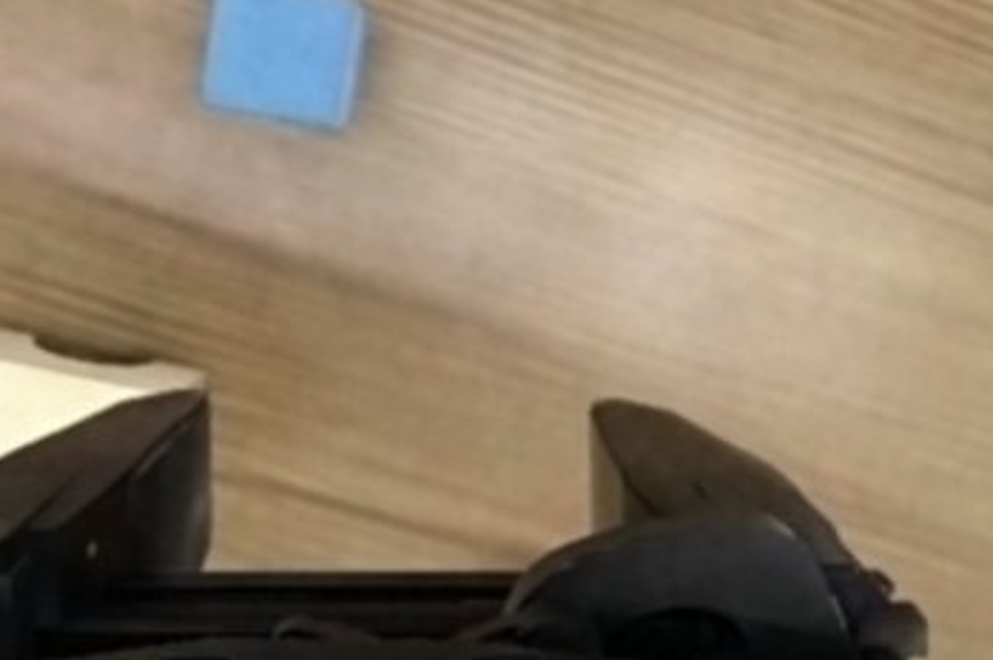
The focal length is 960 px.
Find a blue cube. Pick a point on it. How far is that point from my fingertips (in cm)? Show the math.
Where the fingertips would meet: pixel (400, 471), depth ≈ 13.3 cm
Blue cube: pixel (271, 55), depth ≈ 20.0 cm
Forward = object depth − fingertip depth = 20.0 − 13.3 = 6.7 cm
Right of the fingertips ≈ -3.0 cm
Down from the fingertips ≈ -6.7 cm
Straight-line distance = √(forward² + right² + down²) = √(6.7² + (-3.0)² + (-6.7)²) = 9.9 cm
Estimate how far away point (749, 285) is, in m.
0.258
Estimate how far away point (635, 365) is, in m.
0.260
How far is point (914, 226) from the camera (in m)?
0.257
